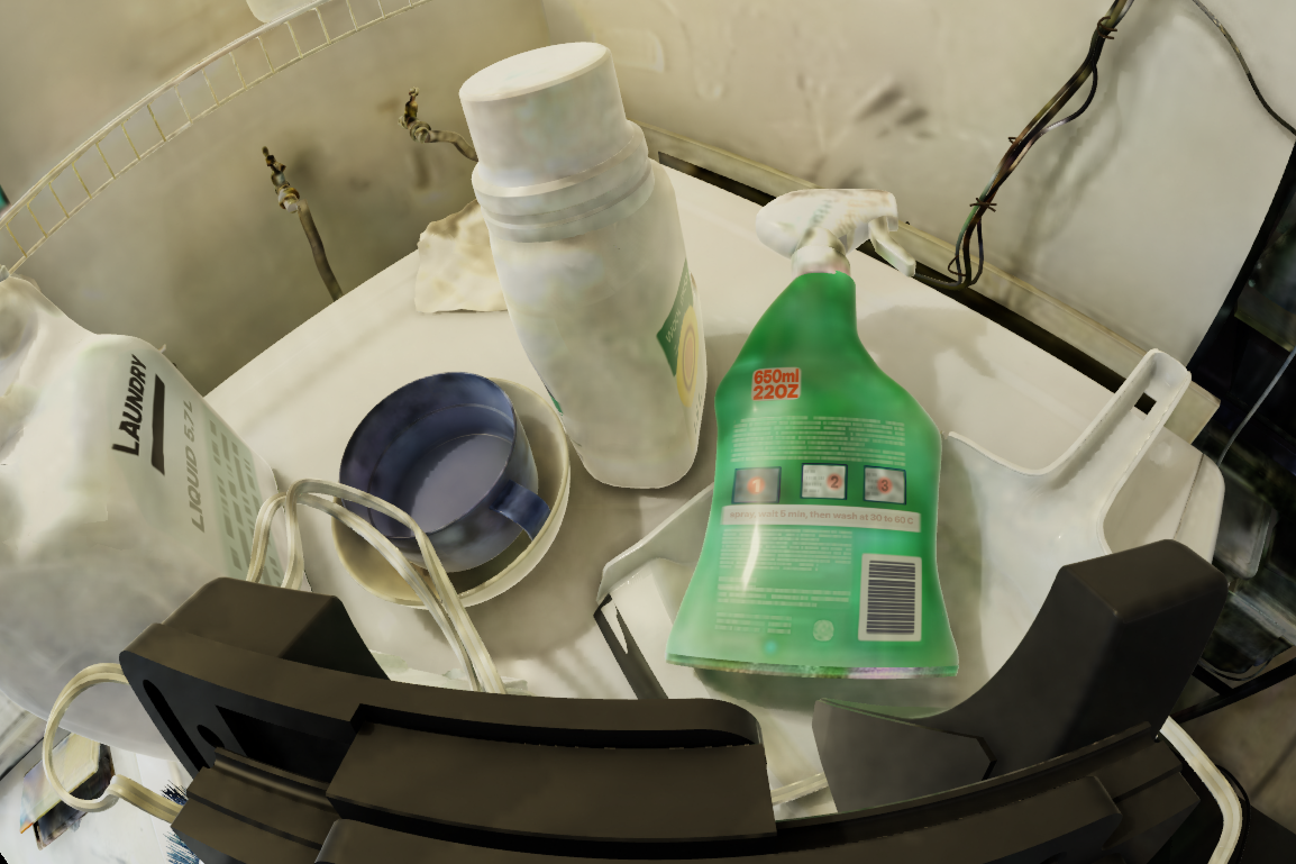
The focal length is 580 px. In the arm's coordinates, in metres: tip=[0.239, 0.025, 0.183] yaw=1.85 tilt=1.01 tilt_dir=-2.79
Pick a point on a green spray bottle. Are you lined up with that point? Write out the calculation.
Green spray bottle: at (790, 515)
Spot straight below the gripper: (722, 751)
Gap right in the image ≈ 0.036 m
Gap up in the image ≈ 0.085 m
Image right, in the arm's axes = (cos(yaw), sin(yaw)) = (cos(1.85), sin(1.85)) = (-0.276, 0.961)
Image up, in the arm's axes = (-sin(yaw), cos(yaw)) = (-0.961, -0.276)
Move = gap right × image right + gap up × image up = 0.036 × (-0.276, 0.961) + 0.085 × (-0.961, -0.276) = (-0.092, 0.011) m
Goal = tip + move = (0.239, 0.025) + (-0.092, 0.011) = (0.147, 0.036) m
Distance to move = √((-0.092)² + 0.011²) = 0.093 m
Lined up (within 0.02 m)? 0.093 ≥ 0.02, so no
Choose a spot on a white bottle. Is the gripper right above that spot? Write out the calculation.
White bottle: at (629, 405)
Spot straight below the gripper: (722, 751)
Gap right in the image ≈ -0.030 m
Gap up in the image ≈ 0.144 m
Image right, in the arm's axes = (cos(yaw), sin(yaw)) = (cos(1.85), sin(1.85)) = (-0.276, 0.961)
Image up, in the arm's axes = (-sin(yaw), cos(yaw)) = (-0.961, -0.276)
Move = gap right × image right + gap up × image up = -0.030 × (-0.276, 0.961) + 0.144 × (-0.961, -0.276) = (-0.130, -0.069) m
Goal = tip + move = (0.239, 0.025) + (-0.130, -0.069) = (0.109, -0.044) m
Distance to move = √((-0.130)² + (-0.069)²) = 0.147 m
Lined up (within 0.02 m)? 0.147 ≥ 0.02, so no
